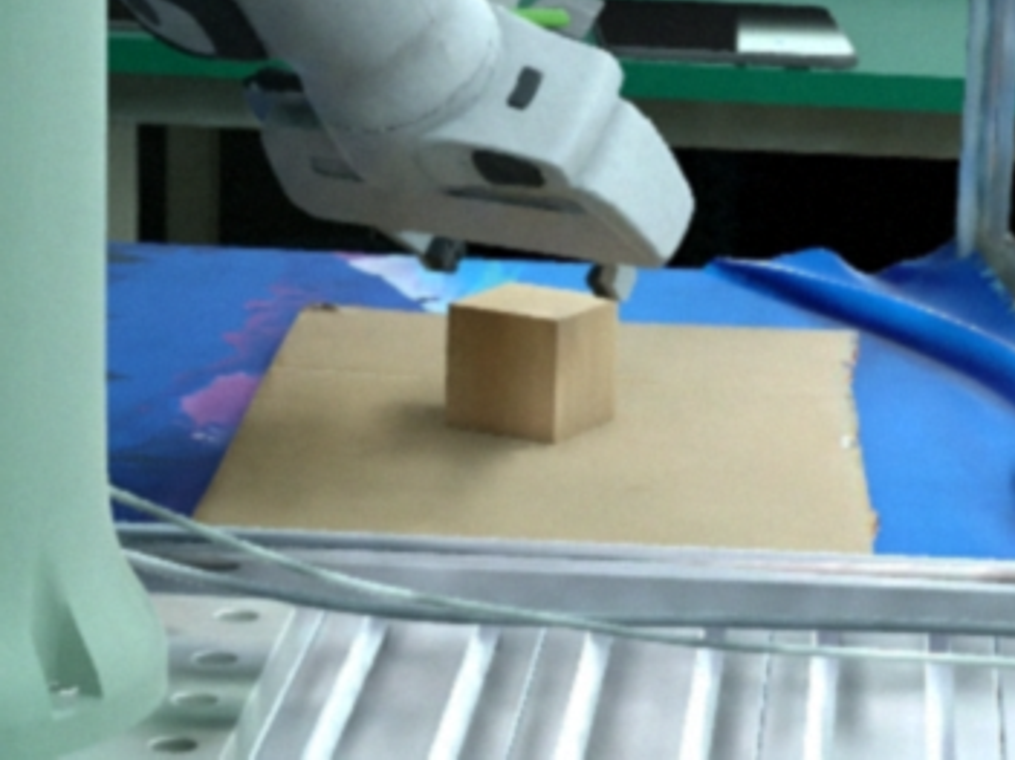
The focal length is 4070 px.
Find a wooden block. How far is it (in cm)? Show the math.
Position in the image: (545, 336)
Opposite edges: (445, 360), (615, 366)
Size in pixels = sqrt((615 - 445)^2 + (366 - 360)^2) = 170 px
Real size: about 8.2 cm
Depth = focal length * real size / size in pixels = 4070 * 8.2 / 170 = 196.3 cm
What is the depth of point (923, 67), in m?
2.992
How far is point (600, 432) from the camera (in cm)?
191.5
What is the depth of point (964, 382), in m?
2.076
